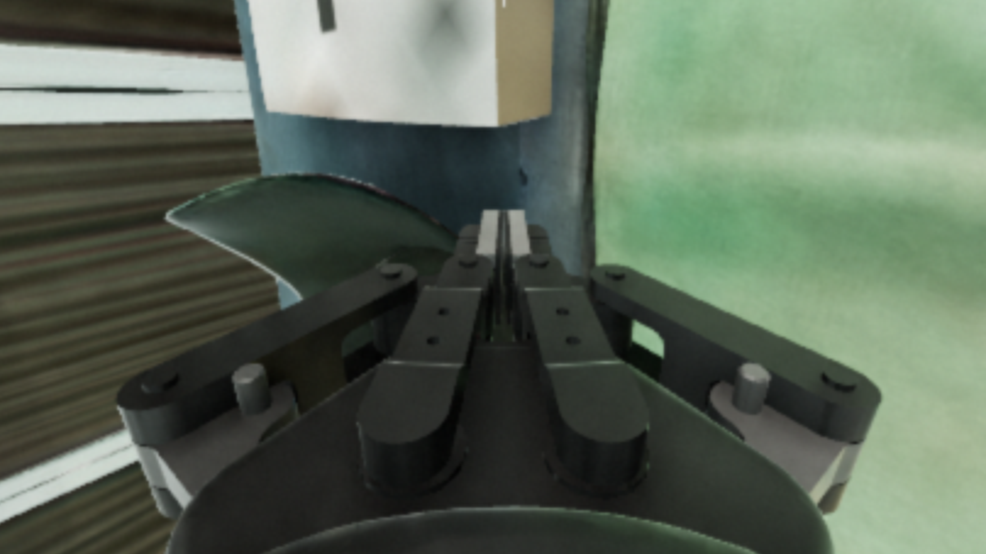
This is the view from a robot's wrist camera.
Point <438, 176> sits 135 mm from the gripper's fingertips.
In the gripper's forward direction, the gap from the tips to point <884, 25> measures 5 mm.
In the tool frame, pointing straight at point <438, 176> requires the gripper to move down.
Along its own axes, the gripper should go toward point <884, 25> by 111 mm to the right and 67 mm up.
